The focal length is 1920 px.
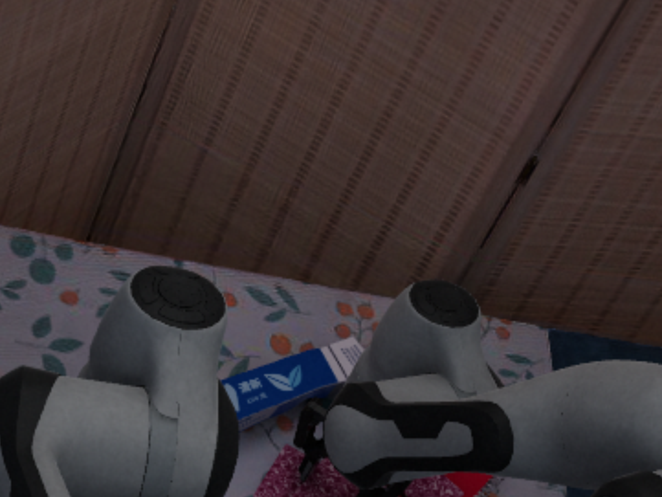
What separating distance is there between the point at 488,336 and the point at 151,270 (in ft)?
3.319

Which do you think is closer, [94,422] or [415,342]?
[94,422]

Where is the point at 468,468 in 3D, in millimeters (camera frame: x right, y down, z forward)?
(118, 189, 1648)

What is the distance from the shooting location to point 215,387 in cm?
133.7

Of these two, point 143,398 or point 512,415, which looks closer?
point 143,398

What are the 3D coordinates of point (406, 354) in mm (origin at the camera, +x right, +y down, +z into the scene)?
(72, 102, 1834)

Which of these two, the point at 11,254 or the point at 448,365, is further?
the point at 11,254

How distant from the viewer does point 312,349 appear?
2153 mm

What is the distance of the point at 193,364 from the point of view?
1.318 m

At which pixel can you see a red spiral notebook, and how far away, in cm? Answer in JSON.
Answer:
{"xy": [475, 485], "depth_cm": 214.3}

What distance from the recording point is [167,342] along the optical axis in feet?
4.312

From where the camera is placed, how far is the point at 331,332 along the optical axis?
2.232 metres

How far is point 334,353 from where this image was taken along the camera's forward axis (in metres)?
2.164

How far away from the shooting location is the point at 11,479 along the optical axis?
1.231 m

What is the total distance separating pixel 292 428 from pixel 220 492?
808 millimetres

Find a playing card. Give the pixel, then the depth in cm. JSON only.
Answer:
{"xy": [288, 483], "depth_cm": 207.5}

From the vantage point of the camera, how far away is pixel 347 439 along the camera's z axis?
1.760 meters

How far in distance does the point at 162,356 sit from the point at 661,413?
1.393 ft

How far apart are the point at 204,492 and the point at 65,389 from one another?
0.386 feet
